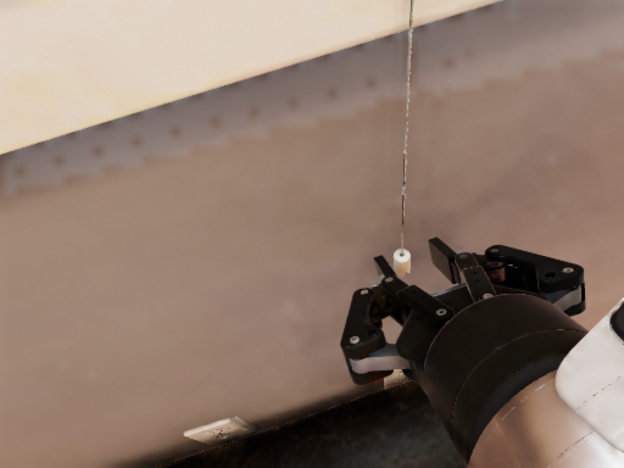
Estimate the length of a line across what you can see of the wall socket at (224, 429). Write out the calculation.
Actual size ≈ 8.5 cm
Edges: (193, 439), (247, 422)
Size in the image = √((247 - 193)² + (439 - 422)²) = 57 px
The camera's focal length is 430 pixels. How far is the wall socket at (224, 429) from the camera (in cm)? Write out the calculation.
Depth = focal length · actual size / size in the image = 430 · 8.5 / 57 = 64.1 cm
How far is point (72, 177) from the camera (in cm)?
20.8
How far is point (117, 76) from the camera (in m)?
0.155
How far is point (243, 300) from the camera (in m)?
0.351
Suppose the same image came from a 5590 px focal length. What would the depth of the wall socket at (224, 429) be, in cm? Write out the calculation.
Depth = focal length · actual size / size in the image = 5590 · 8.5 / 57 = 833.6 cm
